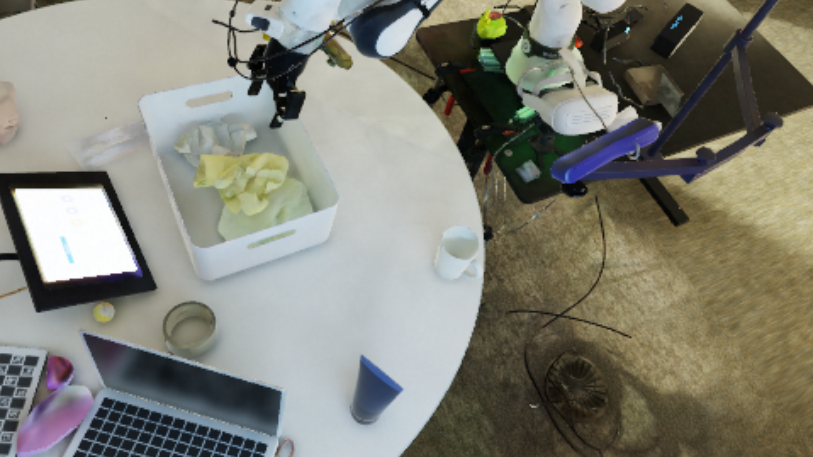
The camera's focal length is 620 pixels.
| object width the black tablet at column 44, row 216 (m) | 0.22 |
| d(the white mug at column 448, row 259, the black tablet at column 44, row 216) (m) | 0.76 |
| the black tablet at column 44, row 216 camera distance (m) | 1.15 |
